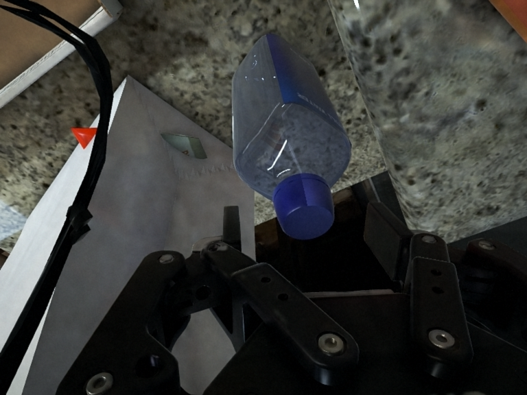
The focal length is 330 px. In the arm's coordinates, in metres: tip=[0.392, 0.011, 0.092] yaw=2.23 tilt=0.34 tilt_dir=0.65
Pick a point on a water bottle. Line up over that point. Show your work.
Water bottle: at (277, 116)
Going straight down, the gripper lands at: (272, 85)
Error right in the image ≈ -0.010 m
Error up in the image ≈ 0.036 m, ignoring height (the point only appears below the landing spot because of the viewpoint)
Image right, in the arm's axes = (cos(yaw), sin(yaw)) = (cos(2.23), sin(2.23)) = (-0.612, 0.790)
Image up, in the arm's axes = (-sin(yaw), cos(yaw)) = (-0.790, -0.612)
Move = error right × image right + error up × image up = -0.010 × (-0.612, 0.790) + 0.036 × (-0.790, -0.612) = (-0.022, -0.030) m
New position = tip + move = (0.392, 0.011) + (-0.022, -0.030) = (0.370, -0.019) m
Length of the move = √((-0.022)² + (-0.030)²) = 0.037 m
Lined up before moving (within 0.02 m)? 0.037 ≥ 0.02, so no
